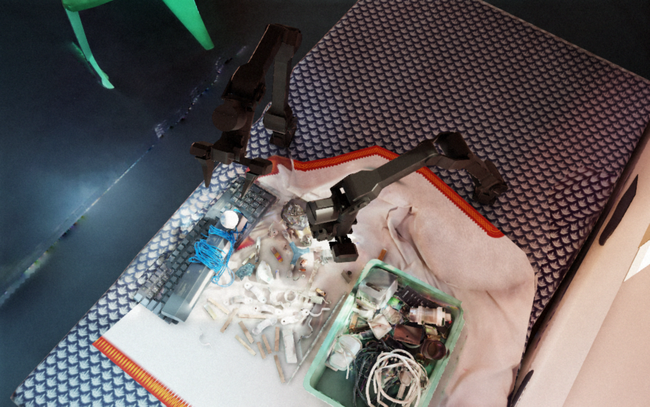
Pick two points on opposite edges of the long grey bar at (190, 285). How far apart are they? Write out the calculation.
Actual size: about 15.6 cm
Edge pixels: (171, 318), (204, 264)
Apparent size = sqrt((204 - 171)^2 + (318 - 264)^2) = 63 px
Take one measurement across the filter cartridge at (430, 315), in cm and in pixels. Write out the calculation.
Actual size: about 10.2 cm
Edge pixels: (409, 314), (450, 317)
Apparent size = sqrt((450 - 409)^2 + (317 - 314)^2) = 41 px
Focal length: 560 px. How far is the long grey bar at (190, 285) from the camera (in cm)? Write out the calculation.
Distance from the camera = focal length * actual size / apparent size = 560 * 15.6 / 63 = 138.7 cm
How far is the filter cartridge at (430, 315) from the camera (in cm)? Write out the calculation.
Distance from the camera = focal length * actual size / apparent size = 560 * 10.2 / 41 = 139.3 cm
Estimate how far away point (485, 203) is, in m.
1.600
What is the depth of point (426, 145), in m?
1.254
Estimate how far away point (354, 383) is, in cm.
138.1
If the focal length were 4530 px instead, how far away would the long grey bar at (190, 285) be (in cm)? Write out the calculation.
Distance from the camera = focal length * actual size / apparent size = 4530 * 15.6 / 63 = 1121.7 cm
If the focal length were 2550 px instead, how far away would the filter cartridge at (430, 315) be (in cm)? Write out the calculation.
Distance from the camera = focal length * actual size / apparent size = 2550 * 10.2 / 41 = 634.4 cm
